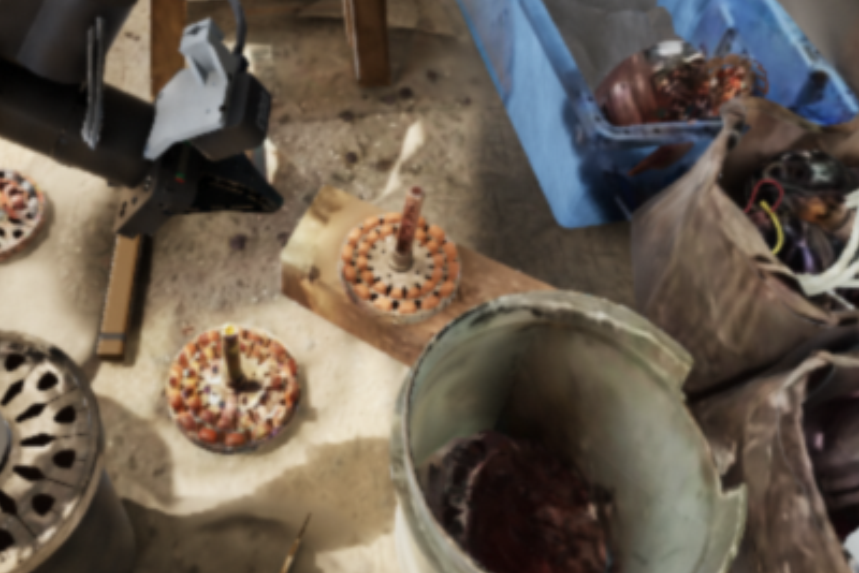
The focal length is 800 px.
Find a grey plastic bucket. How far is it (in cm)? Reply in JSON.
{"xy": [529, 385], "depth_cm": 70.3}
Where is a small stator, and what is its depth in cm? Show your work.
Pixel: (220, 389)
Opposite edges: (165, 389), (300, 389)
Size in the image = 300 − 165 = 135 px
Actual size ≈ 13.3 cm
Depth = focal length × actual size ÷ size in the image = 800 × 13.3 ÷ 135 = 78.8 cm
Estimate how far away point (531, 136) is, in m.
1.004
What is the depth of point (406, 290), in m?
0.789
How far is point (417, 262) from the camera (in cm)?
80.8
